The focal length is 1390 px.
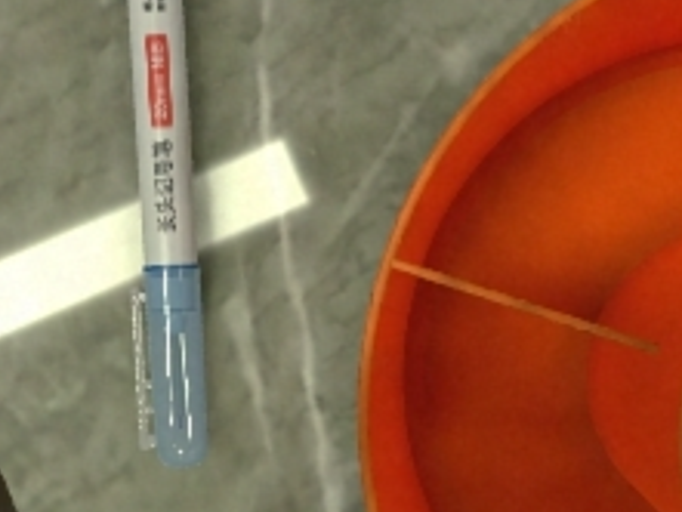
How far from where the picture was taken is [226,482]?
30.2 cm

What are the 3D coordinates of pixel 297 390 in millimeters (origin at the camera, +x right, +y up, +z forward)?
(-9, -29, 302)

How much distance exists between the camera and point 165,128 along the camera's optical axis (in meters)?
0.29

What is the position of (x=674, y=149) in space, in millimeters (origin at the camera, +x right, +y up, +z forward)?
(67, 21, 277)

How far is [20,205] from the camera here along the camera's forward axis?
0.30 metres

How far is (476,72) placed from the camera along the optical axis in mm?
301

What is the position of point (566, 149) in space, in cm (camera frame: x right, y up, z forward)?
(4.5, 2.1, 27.8)

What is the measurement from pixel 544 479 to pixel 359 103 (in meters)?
0.09

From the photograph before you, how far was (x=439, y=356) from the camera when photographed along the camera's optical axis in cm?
27.8

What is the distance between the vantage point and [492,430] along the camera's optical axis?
10.94 inches

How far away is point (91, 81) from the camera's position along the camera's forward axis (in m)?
0.30

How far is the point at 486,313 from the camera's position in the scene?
0.28 m

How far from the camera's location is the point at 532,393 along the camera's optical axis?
0.28 meters
